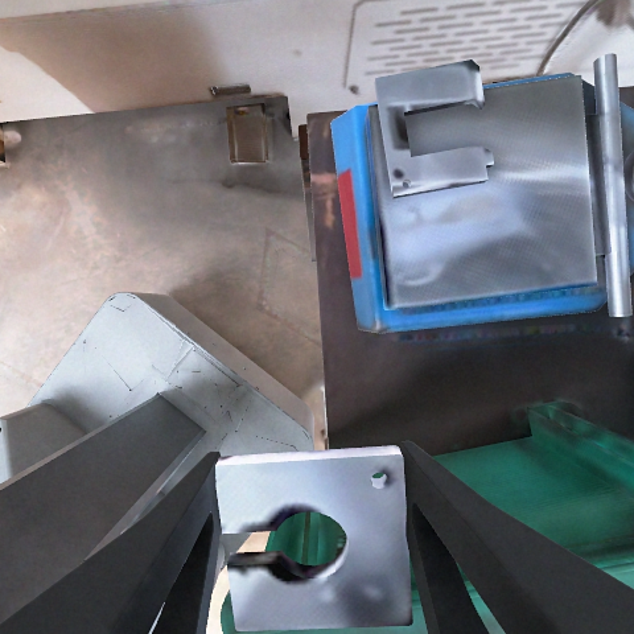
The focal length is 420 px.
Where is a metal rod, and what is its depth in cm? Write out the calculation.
Location: (610, 105)
Edges: (604, 55), (620, 316)
Apparent size = sqrt((620 - 604)^2 + (316 - 55)^2) = 261 px
Physical size ≈ 13.5 cm
Depth = focal length * physical size / apparent size = 420 * 13.5 / 261 = 21.7 cm
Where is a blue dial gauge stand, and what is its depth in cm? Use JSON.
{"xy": [538, 226], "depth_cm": 20.9}
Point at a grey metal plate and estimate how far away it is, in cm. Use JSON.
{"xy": [451, 89], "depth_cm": 20.5}
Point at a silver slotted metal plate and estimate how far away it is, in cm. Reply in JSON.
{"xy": [317, 595], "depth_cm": 10.7}
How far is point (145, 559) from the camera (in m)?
0.064
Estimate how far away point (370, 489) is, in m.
0.101
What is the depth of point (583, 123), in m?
0.207
